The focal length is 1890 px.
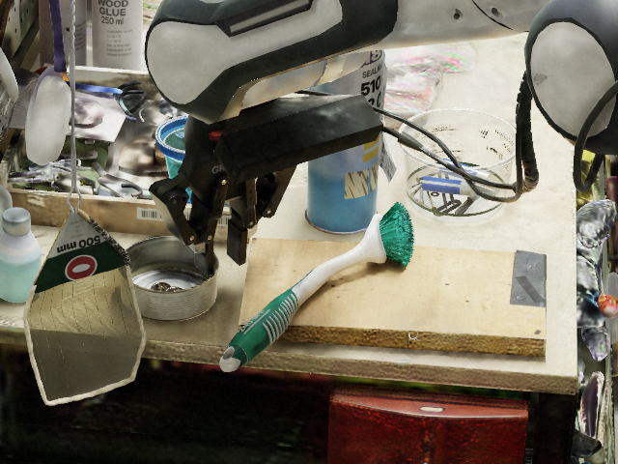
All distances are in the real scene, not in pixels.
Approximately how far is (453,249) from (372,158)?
0.369ft

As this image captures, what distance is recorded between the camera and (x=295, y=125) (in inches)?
59.25

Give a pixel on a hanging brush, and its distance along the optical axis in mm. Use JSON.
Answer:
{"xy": [53, 115], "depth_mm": 1473}

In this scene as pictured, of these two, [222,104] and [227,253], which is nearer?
[222,104]

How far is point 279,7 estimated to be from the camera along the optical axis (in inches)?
50.39

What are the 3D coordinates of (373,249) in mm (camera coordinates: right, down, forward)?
(56, 16, 1650)

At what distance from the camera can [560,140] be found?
6.254ft

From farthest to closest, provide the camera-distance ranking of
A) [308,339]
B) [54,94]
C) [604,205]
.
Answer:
[604,205]
[308,339]
[54,94]

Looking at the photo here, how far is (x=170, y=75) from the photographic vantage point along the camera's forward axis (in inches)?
53.96

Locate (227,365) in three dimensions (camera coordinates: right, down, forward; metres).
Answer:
(-0.066, 0.108, 1.526)

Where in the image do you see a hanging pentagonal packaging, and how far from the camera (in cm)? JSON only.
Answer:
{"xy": [73, 304], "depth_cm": 156.9}

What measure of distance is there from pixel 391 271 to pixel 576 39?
24.82 inches

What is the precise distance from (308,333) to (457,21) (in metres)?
0.446

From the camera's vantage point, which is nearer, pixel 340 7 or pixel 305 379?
pixel 340 7

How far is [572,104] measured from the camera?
1068mm

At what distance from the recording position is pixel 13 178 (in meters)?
1.798

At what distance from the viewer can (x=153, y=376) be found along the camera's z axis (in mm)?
1651

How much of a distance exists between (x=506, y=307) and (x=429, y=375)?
9.3 cm

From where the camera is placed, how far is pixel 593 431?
1.792m
